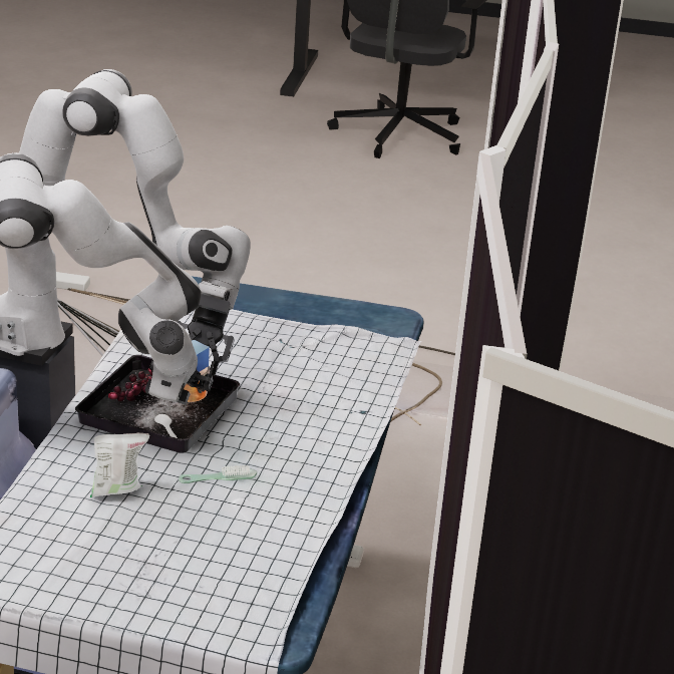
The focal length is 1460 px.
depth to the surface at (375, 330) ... 3.67 m.
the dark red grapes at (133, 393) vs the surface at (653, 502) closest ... The surface at (653, 502).
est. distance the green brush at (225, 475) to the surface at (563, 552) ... 1.63 m.
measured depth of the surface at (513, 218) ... 2.22 m.
